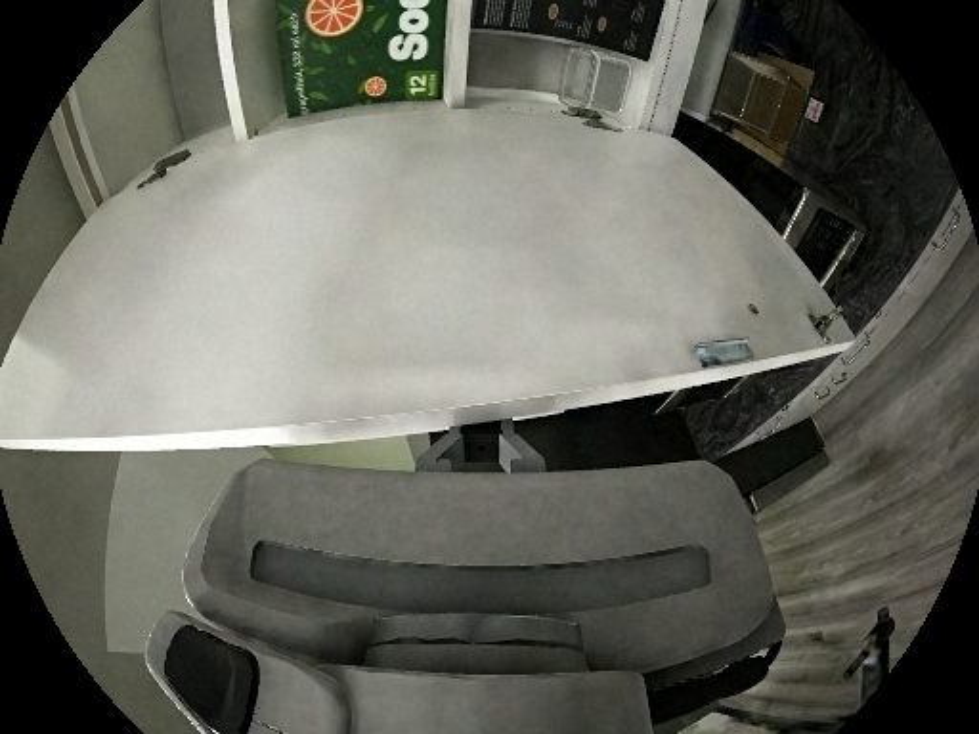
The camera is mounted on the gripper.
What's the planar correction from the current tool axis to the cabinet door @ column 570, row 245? 2.1 inches to the right and 2.9 inches up
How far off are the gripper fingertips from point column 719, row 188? about 15.7 inches
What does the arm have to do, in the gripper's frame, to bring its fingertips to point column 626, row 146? 6.5 inches to the right, 6.6 inches up and 11.2 inches forward
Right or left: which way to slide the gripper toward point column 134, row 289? left
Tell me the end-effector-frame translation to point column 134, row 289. 10.3 inches to the left, 3.2 inches up and 1.2 inches forward
